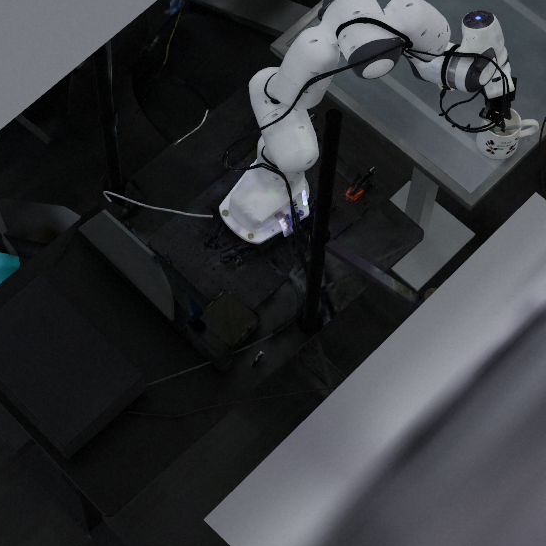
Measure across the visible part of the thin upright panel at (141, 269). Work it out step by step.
Real size ≈ 32.7 cm
Edges: (89, 220), (195, 320)
Size in pixels = √((195 - 89)² + (320 - 220)²) = 146 px
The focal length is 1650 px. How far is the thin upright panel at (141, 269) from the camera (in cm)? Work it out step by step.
Depth = focal length · real size / size in pixels = 1650 · 32.7 / 146 = 369.6 cm
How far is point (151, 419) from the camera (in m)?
3.723
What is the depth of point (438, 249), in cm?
506.7
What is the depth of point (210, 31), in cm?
489.1
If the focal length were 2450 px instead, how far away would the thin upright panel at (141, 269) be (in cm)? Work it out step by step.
Depth = focal length · real size / size in pixels = 2450 · 32.7 / 146 = 548.7 cm
